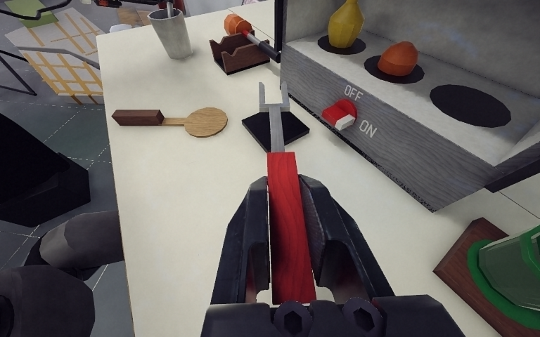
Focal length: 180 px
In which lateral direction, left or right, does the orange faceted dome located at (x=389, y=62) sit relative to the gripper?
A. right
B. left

A. right

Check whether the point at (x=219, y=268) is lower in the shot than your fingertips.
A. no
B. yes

B. yes

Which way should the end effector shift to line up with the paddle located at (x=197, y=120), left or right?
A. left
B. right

A. left

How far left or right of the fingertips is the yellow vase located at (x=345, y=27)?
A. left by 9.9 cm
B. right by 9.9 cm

B. right by 9.9 cm

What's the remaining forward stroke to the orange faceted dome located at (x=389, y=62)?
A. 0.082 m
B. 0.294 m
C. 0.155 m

C. 0.155 m

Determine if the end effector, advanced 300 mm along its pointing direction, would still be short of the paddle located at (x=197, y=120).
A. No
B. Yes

A. No

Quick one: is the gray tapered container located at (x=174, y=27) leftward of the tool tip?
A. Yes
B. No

A. Yes

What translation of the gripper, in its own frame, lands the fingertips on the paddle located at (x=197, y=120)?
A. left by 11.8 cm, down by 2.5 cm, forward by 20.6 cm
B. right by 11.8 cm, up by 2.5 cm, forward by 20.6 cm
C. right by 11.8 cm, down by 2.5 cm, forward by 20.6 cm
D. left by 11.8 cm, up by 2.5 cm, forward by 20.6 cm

A. left by 11.8 cm, down by 2.5 cm, forward by 20.6 cm

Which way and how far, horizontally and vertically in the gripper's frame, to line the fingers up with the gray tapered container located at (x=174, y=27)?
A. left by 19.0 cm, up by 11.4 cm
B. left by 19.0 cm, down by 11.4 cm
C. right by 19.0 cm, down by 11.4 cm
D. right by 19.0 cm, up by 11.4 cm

A. left by 19.0 cm, up by 11.4 cm

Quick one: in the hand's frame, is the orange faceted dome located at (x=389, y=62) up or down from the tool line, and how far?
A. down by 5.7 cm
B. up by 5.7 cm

B. up by 5.7 cm

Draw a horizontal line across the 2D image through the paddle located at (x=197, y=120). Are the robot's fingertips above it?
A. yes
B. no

B. no

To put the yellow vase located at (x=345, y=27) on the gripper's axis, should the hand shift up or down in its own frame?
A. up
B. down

A. up

